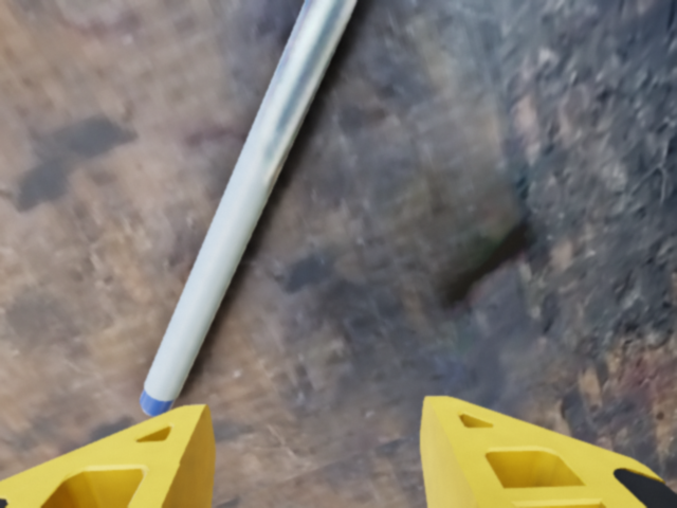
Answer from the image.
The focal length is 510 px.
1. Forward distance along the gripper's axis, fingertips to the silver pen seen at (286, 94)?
3.5 centimetres
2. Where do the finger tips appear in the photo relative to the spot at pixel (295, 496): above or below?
above
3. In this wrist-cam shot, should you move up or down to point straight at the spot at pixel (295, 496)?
down
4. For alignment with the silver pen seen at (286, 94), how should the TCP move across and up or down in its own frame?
left by 0.5 centimetres; up by 5.1 centimetres
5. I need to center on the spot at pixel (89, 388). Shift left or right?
left
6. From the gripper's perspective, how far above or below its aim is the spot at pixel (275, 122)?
up by 4.6 centimetres
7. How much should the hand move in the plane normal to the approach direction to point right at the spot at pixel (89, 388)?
left by 6.1 centimetres; down by 2.4 centimetres
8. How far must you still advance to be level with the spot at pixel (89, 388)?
3.4 centimetres
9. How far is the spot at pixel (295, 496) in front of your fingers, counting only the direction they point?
3.2 centimetres
